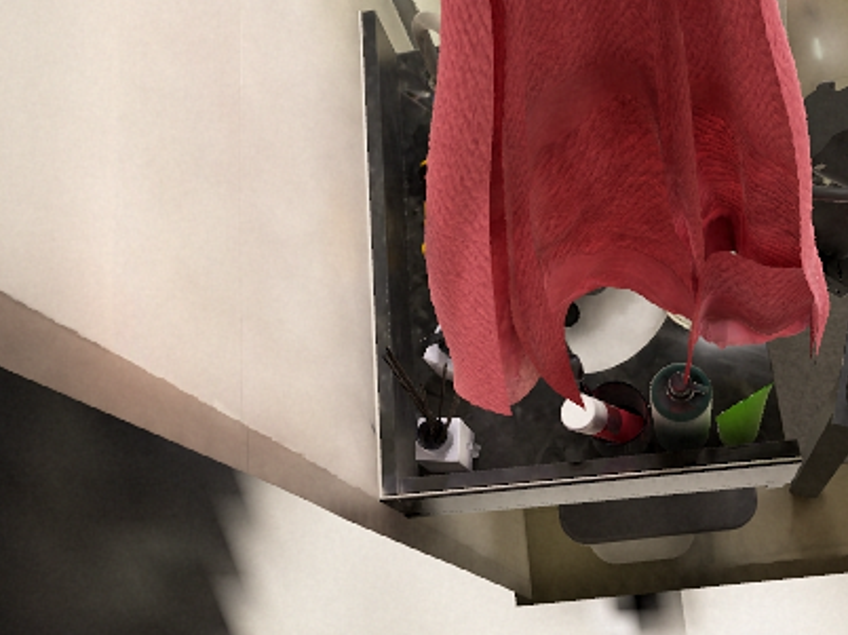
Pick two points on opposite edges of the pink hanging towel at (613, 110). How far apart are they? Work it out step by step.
True size ≈ 13.7 cm
Endpoints: (430, 133), (799, 87)
Size in pixels = sqrt((799 - 430)^2 + (133 - 87)^2) = 372 px
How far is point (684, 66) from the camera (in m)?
0.393
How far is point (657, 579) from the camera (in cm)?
187.2
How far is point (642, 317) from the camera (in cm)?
122.0
